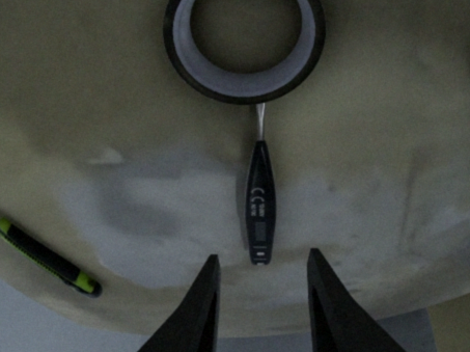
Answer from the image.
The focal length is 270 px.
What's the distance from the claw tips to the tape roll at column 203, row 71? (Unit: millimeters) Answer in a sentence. Distance from the claw tips to the tape roll is estimated at 80 mm.
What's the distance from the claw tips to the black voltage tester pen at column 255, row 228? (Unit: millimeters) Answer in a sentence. Distance from the claw tips to the black voltage tester pen is estimated at 37 mm.
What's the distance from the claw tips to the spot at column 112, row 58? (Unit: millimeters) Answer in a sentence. Distance from the claw tips to the spot at column 112, row 58 is estimated at 106 mm.
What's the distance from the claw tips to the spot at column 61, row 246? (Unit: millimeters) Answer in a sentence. Distance from the claw tips to the spot at column 61, row 246 is estimated at 208 mm.
